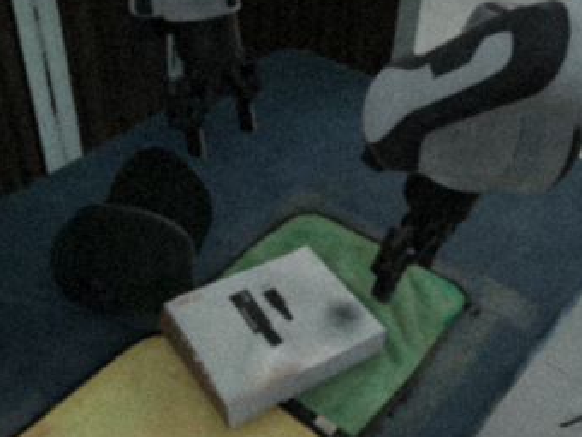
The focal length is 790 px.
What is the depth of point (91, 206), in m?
0.998
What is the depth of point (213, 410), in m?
0.844
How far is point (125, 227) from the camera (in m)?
0.936
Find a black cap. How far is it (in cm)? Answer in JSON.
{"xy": [95, 244], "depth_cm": 92.6}
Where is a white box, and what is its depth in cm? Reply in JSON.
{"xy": [286, 350], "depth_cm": 86.6}
